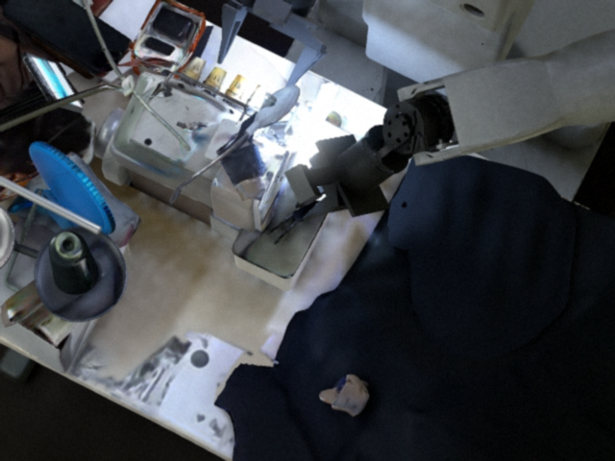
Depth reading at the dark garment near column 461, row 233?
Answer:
roughly 2.6 m
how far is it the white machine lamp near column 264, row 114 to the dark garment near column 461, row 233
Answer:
roughly 0.3 m
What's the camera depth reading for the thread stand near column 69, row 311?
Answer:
roughly 2.3 m
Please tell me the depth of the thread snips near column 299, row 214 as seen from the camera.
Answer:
roughly 2.5 m
